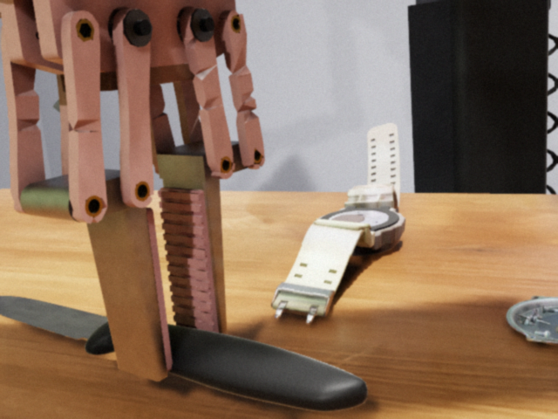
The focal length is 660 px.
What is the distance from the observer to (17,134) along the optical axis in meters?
0.191

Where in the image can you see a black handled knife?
(224, 367)

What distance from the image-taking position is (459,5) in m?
0.806

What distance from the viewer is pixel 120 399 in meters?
0.241

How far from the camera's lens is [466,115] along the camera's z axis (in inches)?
33.02

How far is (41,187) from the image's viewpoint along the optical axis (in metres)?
0.191

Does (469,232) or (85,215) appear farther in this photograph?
(469,232)

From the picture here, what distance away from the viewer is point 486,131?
2.791 ft

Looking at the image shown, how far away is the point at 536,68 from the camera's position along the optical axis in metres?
0.851

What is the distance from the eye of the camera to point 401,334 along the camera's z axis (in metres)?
0.272

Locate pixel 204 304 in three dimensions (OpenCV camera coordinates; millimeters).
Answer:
(-27, 34, 238)

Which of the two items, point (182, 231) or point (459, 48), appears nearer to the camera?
point (182, 231)

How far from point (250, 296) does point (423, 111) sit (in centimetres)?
65.7

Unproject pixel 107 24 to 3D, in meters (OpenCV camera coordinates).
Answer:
(-0.049, -0.052, 0.187)

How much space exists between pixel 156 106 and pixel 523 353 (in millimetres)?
164

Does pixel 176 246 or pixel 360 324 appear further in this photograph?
pixel 360 324

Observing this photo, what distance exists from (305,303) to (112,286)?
0.347ft

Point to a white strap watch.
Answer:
[361,233]

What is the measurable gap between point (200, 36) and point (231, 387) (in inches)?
4.38
